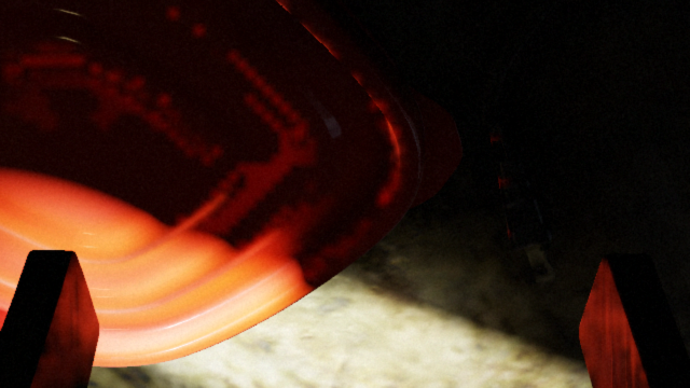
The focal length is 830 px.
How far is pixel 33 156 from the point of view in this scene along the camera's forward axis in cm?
21.3

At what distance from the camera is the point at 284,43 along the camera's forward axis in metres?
0.192

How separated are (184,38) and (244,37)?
0.013m

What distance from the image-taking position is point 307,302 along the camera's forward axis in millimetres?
269

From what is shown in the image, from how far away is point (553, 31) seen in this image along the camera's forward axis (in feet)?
0.643

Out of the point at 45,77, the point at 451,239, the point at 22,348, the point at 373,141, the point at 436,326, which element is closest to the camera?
the point at 22,348

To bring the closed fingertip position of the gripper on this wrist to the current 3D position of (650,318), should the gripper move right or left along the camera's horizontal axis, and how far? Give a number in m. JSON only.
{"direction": "right", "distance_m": 0.044}

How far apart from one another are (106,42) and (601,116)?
12.5cm

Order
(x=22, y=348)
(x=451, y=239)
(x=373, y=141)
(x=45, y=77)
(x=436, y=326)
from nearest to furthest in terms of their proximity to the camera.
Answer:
(x=22, y=348) → (x=45, y=77) → (x=373, y=141) → (x=451, y=239) → (x=436, y=326)

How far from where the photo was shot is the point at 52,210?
0.227m

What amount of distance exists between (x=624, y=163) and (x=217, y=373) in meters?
0.158

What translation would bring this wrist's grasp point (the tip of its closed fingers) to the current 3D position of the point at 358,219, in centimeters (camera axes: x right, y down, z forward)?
(0.4, -0.1, 9.0)

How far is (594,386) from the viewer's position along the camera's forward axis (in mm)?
134

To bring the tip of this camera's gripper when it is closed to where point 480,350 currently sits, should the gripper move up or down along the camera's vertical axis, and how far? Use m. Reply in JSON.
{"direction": "down", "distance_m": 0.048}

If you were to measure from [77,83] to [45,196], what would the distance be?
4.2 cm

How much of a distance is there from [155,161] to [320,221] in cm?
5.1

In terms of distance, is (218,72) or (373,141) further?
(373,141)

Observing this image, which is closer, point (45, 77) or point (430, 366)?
point (45, 77)

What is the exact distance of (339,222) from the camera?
239mm

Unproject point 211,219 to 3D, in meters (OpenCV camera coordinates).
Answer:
(-0.037, 0.007, 0.233)

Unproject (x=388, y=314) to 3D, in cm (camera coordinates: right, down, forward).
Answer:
(1.5, 4.0, 27.7)

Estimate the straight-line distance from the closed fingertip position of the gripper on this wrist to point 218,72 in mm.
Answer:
70

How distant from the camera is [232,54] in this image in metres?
0.190

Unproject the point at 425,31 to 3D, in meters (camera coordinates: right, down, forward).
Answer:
(0.019, -0.038, 0.194)

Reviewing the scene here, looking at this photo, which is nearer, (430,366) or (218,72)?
(218,72)

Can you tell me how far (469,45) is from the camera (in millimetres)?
197
